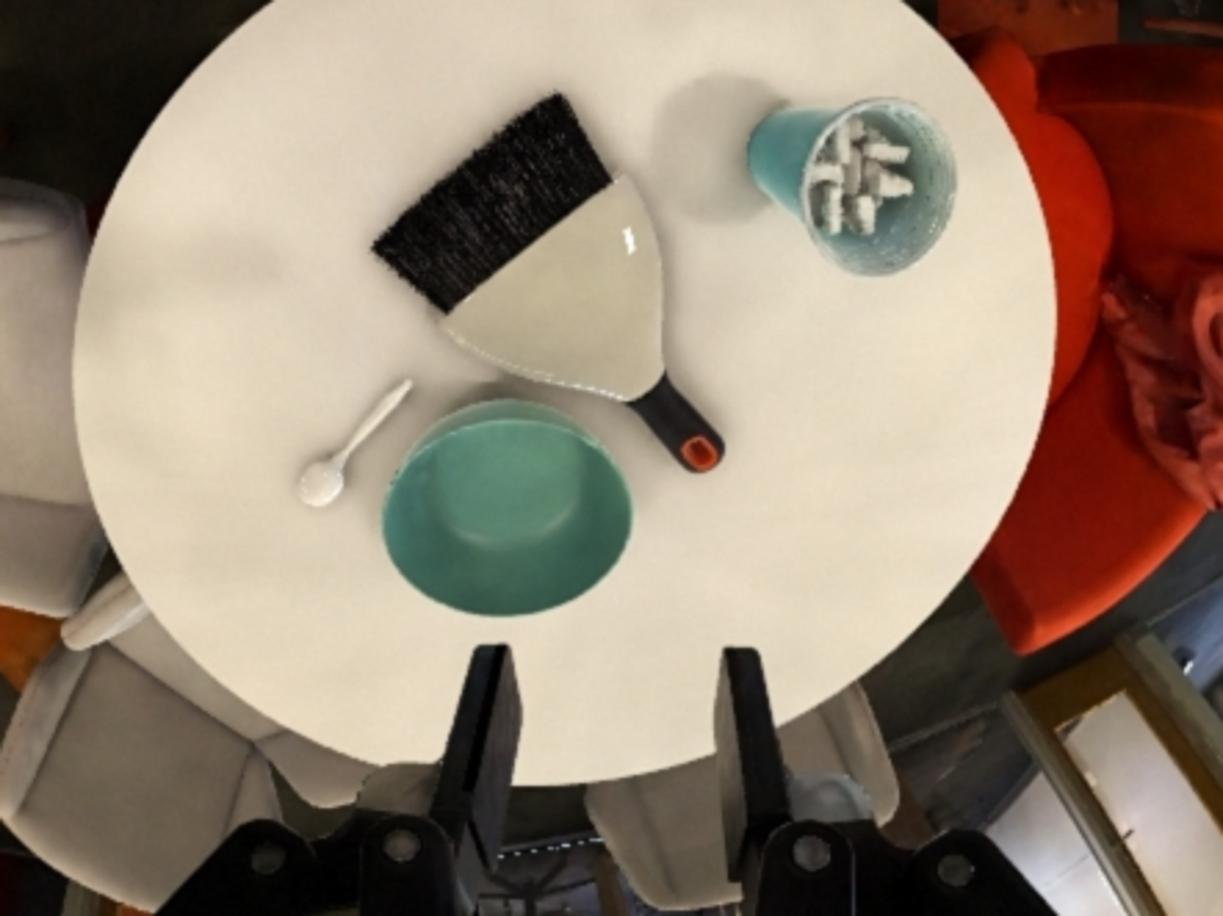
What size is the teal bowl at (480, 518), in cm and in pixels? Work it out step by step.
Physical span ≈ 17.1 cm
Edge pixels: (404, 579), (602, 446)
Span in pixels = √((602 - 404)² + (579 - 446)²) = 239 px
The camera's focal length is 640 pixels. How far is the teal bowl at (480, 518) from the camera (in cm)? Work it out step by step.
Depth = focal length · physical span / span in pixels = 640 · 17.1 / 239 = 45.8 cm
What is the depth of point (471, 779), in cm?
7.9
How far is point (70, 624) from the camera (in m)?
0.63
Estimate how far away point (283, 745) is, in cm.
102.4
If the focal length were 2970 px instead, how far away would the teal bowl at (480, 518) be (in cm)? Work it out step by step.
Depth = focal length · physical span / span in pixels = 2970 · 17.1 / 239 = 212.5 cm
